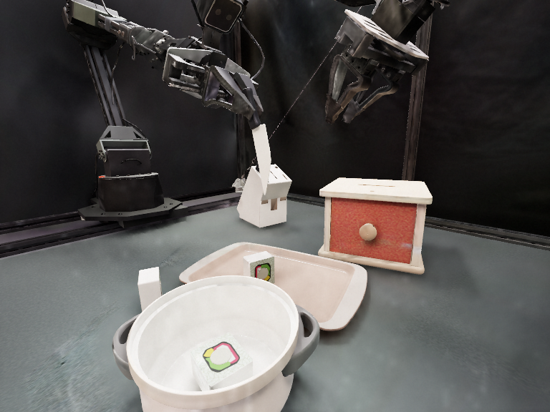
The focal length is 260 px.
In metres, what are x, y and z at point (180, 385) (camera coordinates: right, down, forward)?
(-0.072, 0.138, 0.198)

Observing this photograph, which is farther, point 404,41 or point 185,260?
point 185,260

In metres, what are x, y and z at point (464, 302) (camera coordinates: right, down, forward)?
(0.220, 0.112, 0.299)

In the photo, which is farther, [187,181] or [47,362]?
[187,181]

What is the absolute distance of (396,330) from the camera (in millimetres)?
257

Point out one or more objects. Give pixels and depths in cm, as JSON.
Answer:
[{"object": "wooden box", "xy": [389, 225], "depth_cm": 36.6}, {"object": "kitchen knife", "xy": [259, 139], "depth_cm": 34.3}]

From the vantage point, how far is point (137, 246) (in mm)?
474

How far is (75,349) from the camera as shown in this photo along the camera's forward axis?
0.24 meters

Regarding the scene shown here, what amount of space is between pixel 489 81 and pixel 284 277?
19.88 inches

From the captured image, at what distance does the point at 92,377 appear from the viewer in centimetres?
20.9

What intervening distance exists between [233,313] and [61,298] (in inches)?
9.12

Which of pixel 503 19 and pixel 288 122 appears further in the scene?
pixel 288 122

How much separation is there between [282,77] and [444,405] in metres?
0.81

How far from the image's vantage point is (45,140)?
60.7cm

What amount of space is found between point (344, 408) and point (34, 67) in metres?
0.86

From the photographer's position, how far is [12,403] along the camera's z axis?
189 mm

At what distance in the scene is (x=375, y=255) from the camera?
384 mm

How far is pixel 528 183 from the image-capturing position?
453 millimetres
